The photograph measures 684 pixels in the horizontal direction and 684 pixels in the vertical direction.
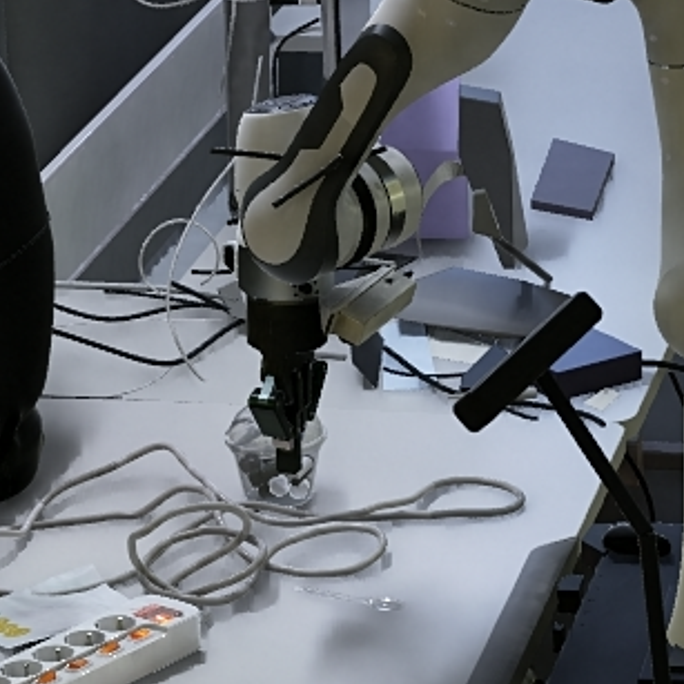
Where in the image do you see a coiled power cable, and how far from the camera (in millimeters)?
[154,587], 3968 millimeters

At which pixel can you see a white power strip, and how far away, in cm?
(143, 629), 383.3 cm

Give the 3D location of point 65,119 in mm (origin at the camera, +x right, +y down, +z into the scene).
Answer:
(-328, -265, 5062)

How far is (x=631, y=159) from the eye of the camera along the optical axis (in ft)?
17.428

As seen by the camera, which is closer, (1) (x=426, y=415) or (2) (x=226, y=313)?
(1) (x=426, y=415)

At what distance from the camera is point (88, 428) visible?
4.446 meters

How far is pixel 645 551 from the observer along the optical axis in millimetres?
3345

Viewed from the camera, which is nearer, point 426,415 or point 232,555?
point 232,555

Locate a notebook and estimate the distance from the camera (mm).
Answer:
(567, 188), 5162 mm

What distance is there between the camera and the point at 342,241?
3.698 m

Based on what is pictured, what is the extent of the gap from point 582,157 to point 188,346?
795 mm

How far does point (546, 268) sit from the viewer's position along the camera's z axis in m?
4.907

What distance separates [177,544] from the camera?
412.5cm

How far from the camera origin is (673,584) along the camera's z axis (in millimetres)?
3854

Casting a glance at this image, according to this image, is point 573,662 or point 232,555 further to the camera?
point 232,555

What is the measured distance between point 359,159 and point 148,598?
1.646 feet

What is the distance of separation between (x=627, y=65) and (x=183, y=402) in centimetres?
140.1

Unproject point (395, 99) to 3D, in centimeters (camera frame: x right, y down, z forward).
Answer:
(4.5, -20.6, 361.8)

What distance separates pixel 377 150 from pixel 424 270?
1.243 metres

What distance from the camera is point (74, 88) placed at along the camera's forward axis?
16.712ft
